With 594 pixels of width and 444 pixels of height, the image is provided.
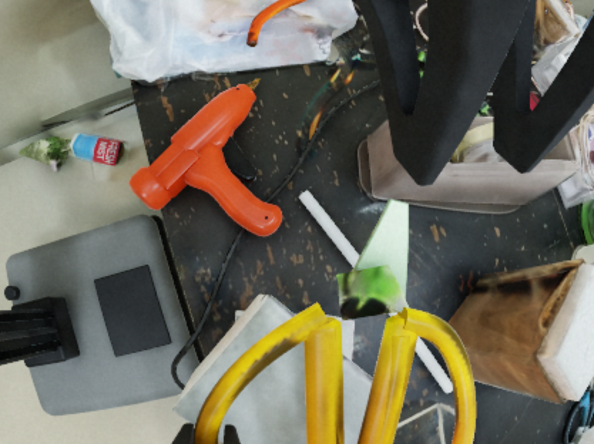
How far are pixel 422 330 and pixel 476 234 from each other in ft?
0.904

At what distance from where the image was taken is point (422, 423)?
0.952 feet

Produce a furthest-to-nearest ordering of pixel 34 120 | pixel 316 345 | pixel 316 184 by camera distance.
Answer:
pixel 34 120 > pixel 316 184 > pixel 316 345

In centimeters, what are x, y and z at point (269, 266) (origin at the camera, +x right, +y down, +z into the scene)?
(-2.3, 3.8, 29.6)

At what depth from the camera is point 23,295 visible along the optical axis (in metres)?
0.696

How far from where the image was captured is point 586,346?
0.578ft

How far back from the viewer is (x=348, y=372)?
14.7 centimetres

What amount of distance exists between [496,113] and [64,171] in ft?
3.940

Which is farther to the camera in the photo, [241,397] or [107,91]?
[107,91]

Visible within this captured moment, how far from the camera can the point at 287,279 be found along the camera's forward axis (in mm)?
297

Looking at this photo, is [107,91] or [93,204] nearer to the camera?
[107,91]

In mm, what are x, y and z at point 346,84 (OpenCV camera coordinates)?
(56, -143, 346)

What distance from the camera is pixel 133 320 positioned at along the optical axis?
73.7 cm

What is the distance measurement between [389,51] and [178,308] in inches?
32.57

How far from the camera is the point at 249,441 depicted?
133 millimetres

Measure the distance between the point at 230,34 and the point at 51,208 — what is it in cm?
95.3

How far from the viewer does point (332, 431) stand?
104mm
